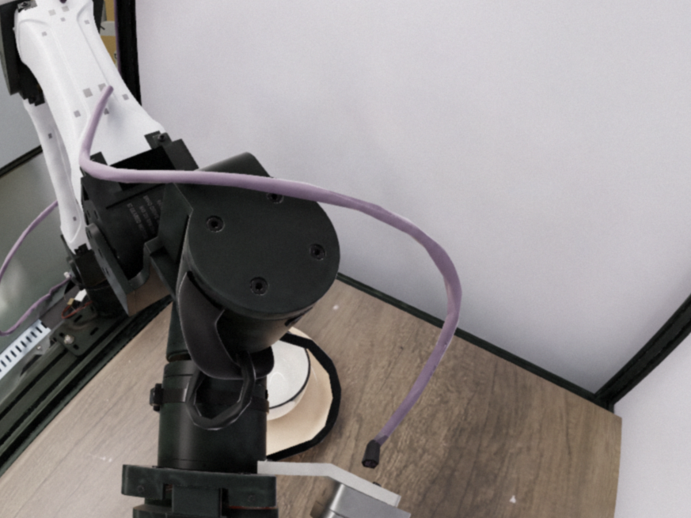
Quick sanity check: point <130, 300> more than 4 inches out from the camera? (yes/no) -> yes
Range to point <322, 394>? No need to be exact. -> ~19 inches
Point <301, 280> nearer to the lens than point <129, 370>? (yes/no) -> yes
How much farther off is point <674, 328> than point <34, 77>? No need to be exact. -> ~7 inches
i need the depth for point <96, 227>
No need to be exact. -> ~8 inches
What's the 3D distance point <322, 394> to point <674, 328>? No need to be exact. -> ~20 inches
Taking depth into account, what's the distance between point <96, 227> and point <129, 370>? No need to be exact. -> ~13 inches
